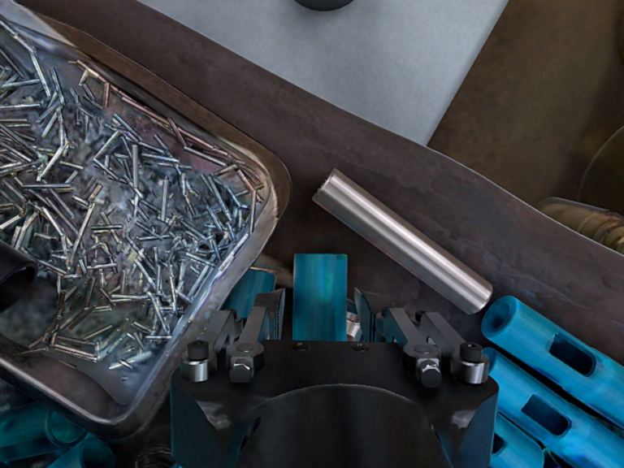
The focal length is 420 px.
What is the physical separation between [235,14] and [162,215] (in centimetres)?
44.4

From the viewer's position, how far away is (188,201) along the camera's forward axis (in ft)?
0.737

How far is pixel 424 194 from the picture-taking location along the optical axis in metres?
0.246

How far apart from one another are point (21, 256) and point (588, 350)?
30.6 centimetres

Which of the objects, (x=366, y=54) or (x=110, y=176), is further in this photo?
(x=366, y=54)

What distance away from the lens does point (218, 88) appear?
240 mm

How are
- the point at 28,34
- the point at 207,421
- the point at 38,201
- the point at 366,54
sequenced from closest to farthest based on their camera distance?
the point at 207,421 < the point at 28,34 < the point at 38,201 < the point at 366,54

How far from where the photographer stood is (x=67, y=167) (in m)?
0.228

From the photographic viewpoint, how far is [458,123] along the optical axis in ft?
2.651

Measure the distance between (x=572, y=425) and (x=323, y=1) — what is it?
50.0cm

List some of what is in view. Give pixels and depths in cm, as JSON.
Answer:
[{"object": "silver metal tube", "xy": [367, 206], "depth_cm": 21.9}]

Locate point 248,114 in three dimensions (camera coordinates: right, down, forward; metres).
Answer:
(-0.037, -0.068, 0.238)

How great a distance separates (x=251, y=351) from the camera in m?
0.119

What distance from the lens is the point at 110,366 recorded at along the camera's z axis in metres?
0.242

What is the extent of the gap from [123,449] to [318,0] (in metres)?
0.504

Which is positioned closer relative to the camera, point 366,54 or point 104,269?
point 104,269

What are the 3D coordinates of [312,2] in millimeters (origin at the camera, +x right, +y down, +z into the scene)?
(1, -290, 519)

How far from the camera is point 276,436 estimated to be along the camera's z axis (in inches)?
3.13
